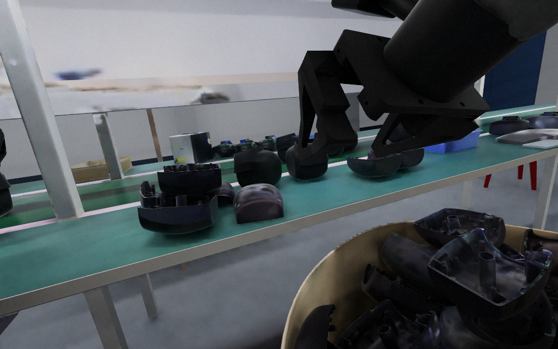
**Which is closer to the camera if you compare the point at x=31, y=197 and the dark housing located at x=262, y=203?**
the dark housing located at x=262, y=203

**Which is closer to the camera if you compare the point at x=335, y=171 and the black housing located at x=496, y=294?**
the black housing located at x=496, y=294

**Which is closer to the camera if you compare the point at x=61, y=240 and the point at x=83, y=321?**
the point at x=61, y=240

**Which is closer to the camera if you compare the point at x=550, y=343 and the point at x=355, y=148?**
the point at x=550, y=343

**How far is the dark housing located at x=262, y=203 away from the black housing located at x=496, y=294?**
353 millimeters

